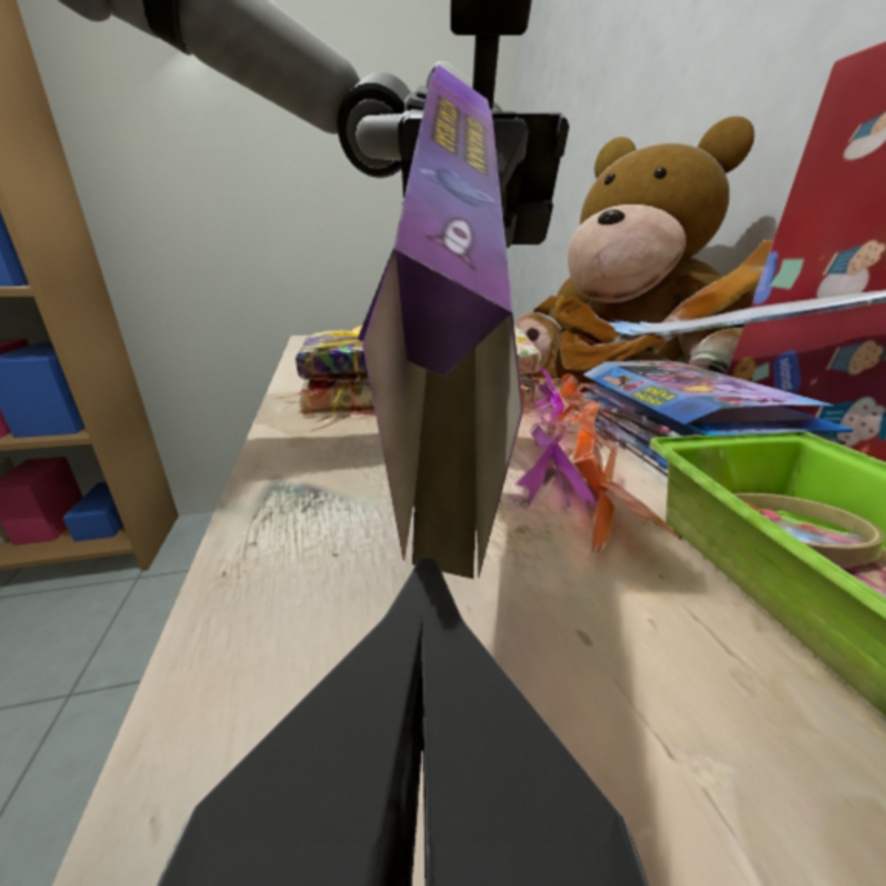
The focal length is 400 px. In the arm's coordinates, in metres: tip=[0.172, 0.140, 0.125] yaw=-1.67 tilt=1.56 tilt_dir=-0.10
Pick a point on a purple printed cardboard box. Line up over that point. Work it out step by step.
Purple printed cardboard box: pixel (457, 266)
Spot straight below the gripper: (424, 780)
Gap right in the image ≈ 0.006 m
Gap up in the image ≈ 0.014 m
Image right, in the arm's axes = (cos(yaw), sin(yaw)) = (cos(-1.67), sin(-1.67)) = (-0.099, -0.995)
Image up, in the arm's axes = (-sin(yaw), cos(yaw)) = (0.995, -0.099)
Move = gap right × image right + gap up × image up = 0.006 × (-0.099, -0.995) + 0.014 × (0.995, -0.099) = (0.013, -0.007) m
Target = tip + move = (0.172, 0.140) + (0.013, -0.007) = (0.185, 0.133) m
Distance to move = √(0.013² + (-0.007)²) = 0.015 m
Already lined up (within 0.02 m)? 0.015 < 0.02, so yes
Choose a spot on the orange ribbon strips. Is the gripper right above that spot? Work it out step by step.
Orange ribbon strips: pixel (597, 480)
Spot straight below the gripper: (424, 780)
Gap right in the image ≈ 0.145 m
Gap up in the image ≈ 0.220 m
Image right, in the arm's axes = (cos(yaw), sin(yaw)) = (cos(-1.67), sin(-1.67)) = (-0.099, -0.995)
Image up, in the arm's axes = (-sin(yaw), cos(yaw)) = (0.995, -0.099)
Move = gap right × image right + gap up × image up = 0.145 × (-0.099, -0.995) + 0.220 × (0.995, -0.099) = (0.205, -0.166) m
Target = tip + move = (0.172, 0.140) + (0.205, -0.166) = (0.377, -0.026) m
Distance to move = √(0.205² + (-0.166)²) = 0.264 m
Lined up (within 0.02 m)? 0.264 ≥ 0.02, so no
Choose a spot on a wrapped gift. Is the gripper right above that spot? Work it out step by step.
Wrapped gift: pixel (319, 391)
Spot straight below the gripper: (424, 780)
Gap right in the image ≈ -0.147 m
Gap up in the image ≈ 0.389 m
Image right, in the arm's axes = (cos(yaw), sin(yaw)) = (cos(-1.67), sin(-1.67)) = (-0.099, -0.995)
Image up, in the arm's axes = (-sin(yaw), cos(yaw)) = (0.995, -0.099)
Move = gap right × image right + gap up × image up = -0.147 × (-0.099, -0.995) + 0.389 × (0.995, -0.099) = (0.402, 0.108) m
Target = tip + move = (0.172, 0.140) + (0.402, 0.108) = (0.574, 0.248) m
Distance to move = √(0.402² + 0.108²) = 0.416 m
Lined up (within 0.02 m)? 0.416 ≥ 0.02, so no
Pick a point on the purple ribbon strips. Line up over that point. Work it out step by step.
Purple ribbon strips: pixel (543, 440)
Spot straight below the gripper: (424, 780)
Gap right in the image ≈ 0.113 m
Gap up in the image ≈ 0.290 m
Image right, in the arm's axes = (cos(yaw), sin(yaw)) = (cos(-1.67), sin(-1.67)) = (-0.099, -0.995)
Image up, in the arm's axes = (-sin(yaw), cos(yaw)) = (0.995, -0.099)
Move = gap right × image right + gap up × image up = 0.113 × (-0.099, -0.995) + 0.290 × (0.995, -0.099) = (0.277, -0.141) m
Target = tip + move = (0.172, 0.140) + (0.277, -0.141) = (0.449, -0.001) m
Distance to move = √(0.277² + (-0.141)²) = 0.311 m
Already lined up (within 0.02 m)? 0.311 ≥ 0.02, so no
